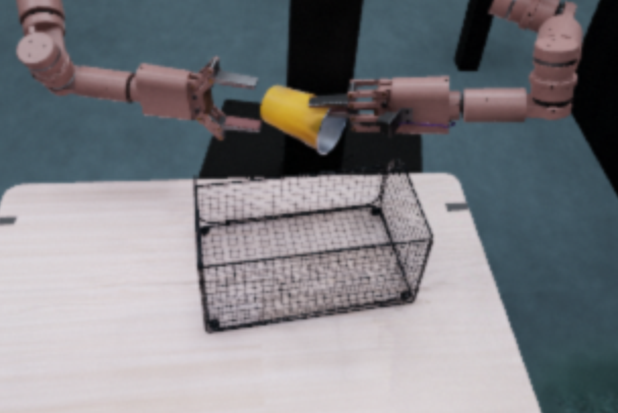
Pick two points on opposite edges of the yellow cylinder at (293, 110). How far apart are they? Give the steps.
Physical size ≈ 13.0 cm
Endpoints: (266, 95), (339, 136)
Apparent size = √((339 − 266)² + (136 − 95)²) = 84 px
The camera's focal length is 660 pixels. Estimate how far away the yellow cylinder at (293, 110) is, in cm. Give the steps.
Distance from the camera = focal length × physical size ÷ apparent size = 660 × 13.0 ÷ 84 = 102.1 cm
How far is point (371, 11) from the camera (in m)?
2.907
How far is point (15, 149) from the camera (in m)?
2.090
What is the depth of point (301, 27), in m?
1.282
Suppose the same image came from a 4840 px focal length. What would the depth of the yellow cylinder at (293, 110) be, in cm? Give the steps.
Distance from the camera = focal length × physical size ÷ apparent size = 4840 × 13.0 ÷ 84 = 749.0 cm
